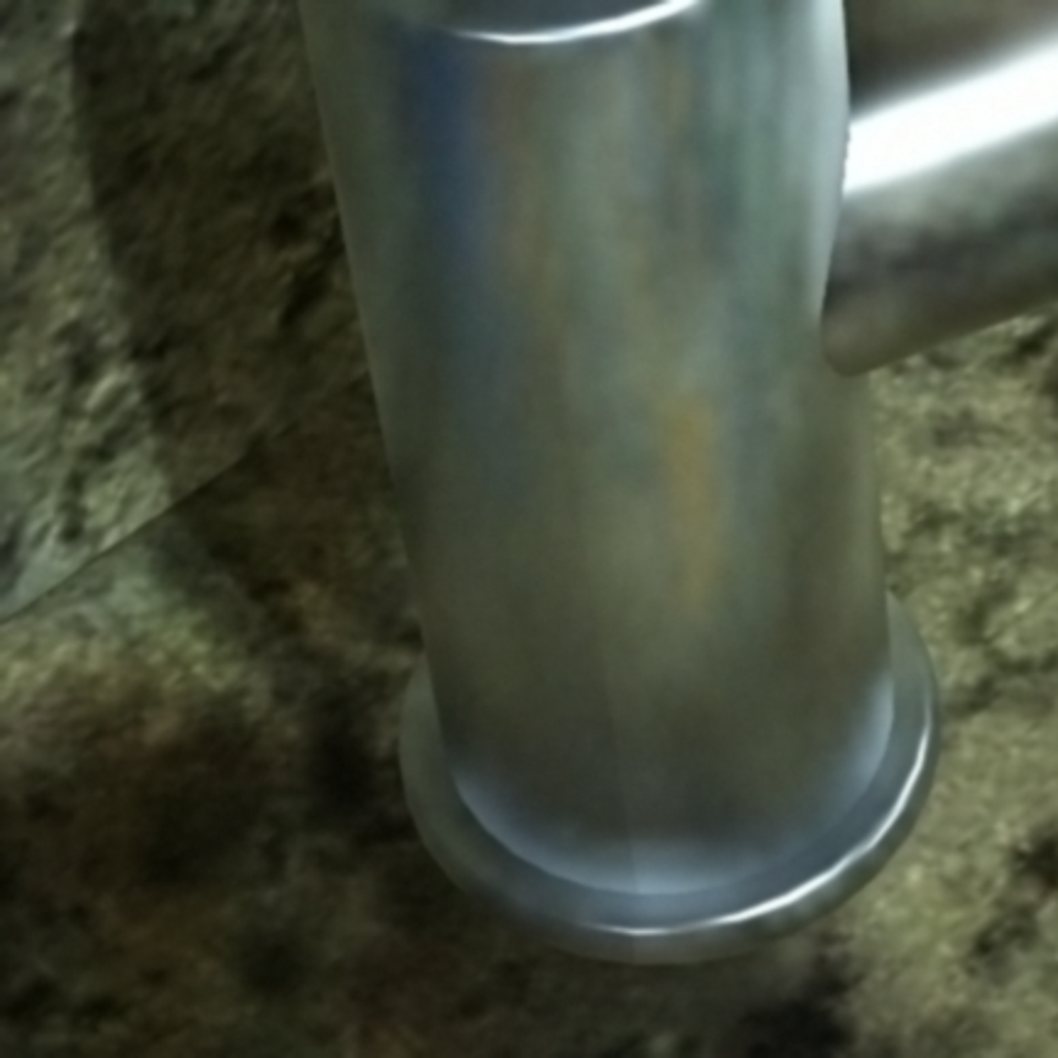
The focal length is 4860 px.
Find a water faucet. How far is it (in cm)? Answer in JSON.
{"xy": [564, 748], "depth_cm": 39.0}
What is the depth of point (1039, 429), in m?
0.443
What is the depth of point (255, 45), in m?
0.411
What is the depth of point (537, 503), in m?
0.366
